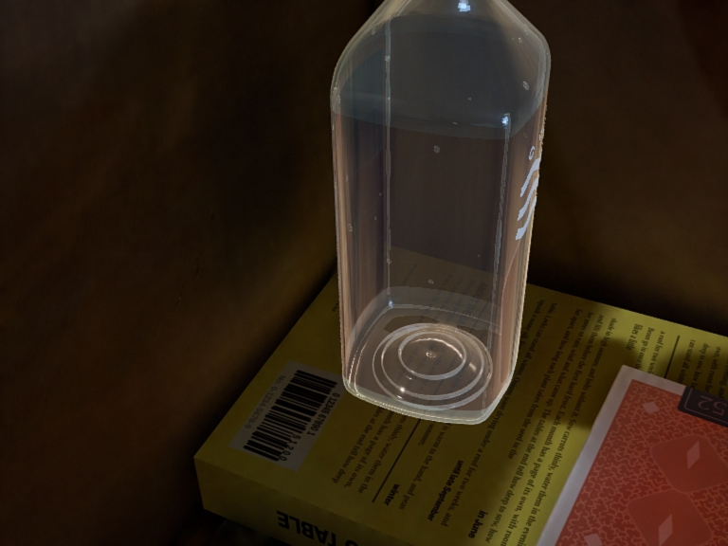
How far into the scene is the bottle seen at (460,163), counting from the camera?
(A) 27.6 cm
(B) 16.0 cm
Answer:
(A) 27.6 cm
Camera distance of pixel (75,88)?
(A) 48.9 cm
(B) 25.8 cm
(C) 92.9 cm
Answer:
(B) 25.8 cm
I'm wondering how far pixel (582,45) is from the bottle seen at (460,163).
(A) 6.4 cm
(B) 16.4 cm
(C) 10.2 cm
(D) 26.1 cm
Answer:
(C) 10.2 cm
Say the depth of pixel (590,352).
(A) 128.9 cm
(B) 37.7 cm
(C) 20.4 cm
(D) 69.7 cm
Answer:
(B) 37.7 cm
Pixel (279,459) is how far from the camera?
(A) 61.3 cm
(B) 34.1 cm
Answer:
(B) 34.1 cm
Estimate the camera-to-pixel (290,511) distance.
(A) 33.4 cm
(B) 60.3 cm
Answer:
(A) 33.4 cm
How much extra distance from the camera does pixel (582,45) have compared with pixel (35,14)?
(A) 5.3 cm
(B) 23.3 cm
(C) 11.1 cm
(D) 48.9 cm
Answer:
(C) 11.1 cm
